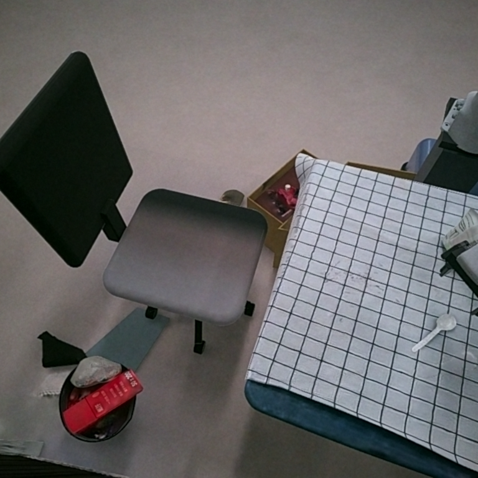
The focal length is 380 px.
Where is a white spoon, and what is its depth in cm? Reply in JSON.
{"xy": [450, 320], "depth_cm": 86.7}
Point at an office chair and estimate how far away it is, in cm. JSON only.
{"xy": [65, 161], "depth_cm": 94.9}
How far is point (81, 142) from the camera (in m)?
0.993
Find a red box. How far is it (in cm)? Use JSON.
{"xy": [125, 381], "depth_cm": 116.5}
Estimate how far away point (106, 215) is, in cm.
116.7
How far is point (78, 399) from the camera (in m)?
1.245
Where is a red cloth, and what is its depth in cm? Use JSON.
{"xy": [288, 195], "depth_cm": 157.2}
